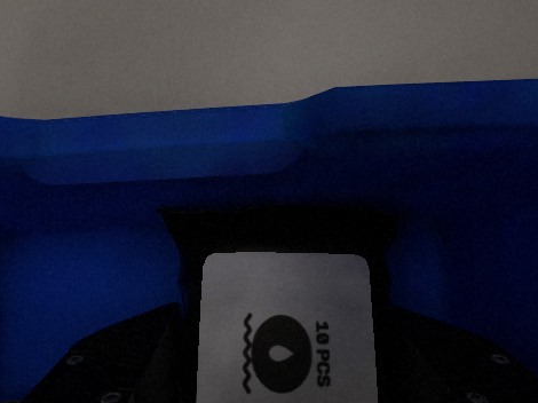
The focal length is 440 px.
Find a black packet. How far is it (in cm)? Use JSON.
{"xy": [321, 300], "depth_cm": 14.0}
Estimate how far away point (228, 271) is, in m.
0.145
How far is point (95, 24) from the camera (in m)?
0.194
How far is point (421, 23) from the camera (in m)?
0.182
